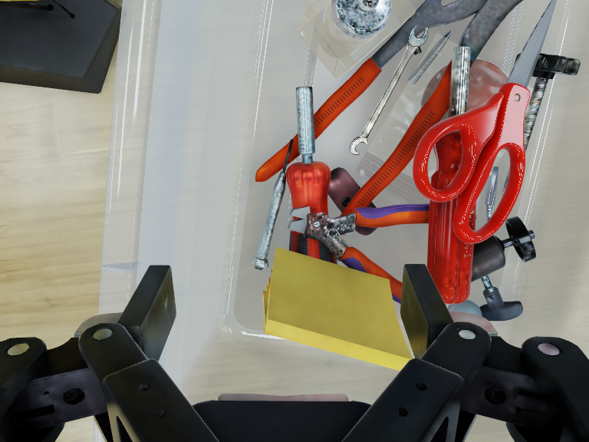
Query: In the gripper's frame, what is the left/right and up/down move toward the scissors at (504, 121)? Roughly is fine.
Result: Right by 12 centimeters; up by 3 centimeters.
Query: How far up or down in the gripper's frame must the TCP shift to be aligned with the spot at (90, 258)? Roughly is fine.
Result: Down by 6 centimeters.
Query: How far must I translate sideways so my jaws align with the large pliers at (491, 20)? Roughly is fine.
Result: Right by 12 centimeters.
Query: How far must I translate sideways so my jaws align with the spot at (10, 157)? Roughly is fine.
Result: Left by 19 centimeters.
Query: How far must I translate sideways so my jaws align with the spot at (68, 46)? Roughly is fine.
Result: Left by 14 centimeters.
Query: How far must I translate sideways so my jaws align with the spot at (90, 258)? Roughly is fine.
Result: Left by 14 centimeters.
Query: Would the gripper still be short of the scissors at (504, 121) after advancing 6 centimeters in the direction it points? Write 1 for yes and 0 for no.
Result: 1
